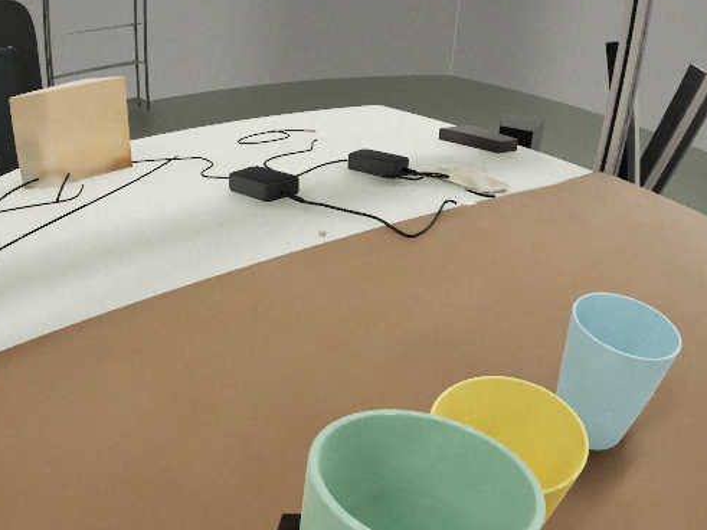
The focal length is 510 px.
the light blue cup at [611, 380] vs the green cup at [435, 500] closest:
The green cup.
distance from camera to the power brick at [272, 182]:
66.6 cm.
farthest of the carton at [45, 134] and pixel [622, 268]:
The carton at [45, 134].
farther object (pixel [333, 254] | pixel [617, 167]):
Pixel [617, 167].
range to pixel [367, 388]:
35.0 cm.
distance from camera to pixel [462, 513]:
15.1 cm.
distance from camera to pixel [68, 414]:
31.0 cm.
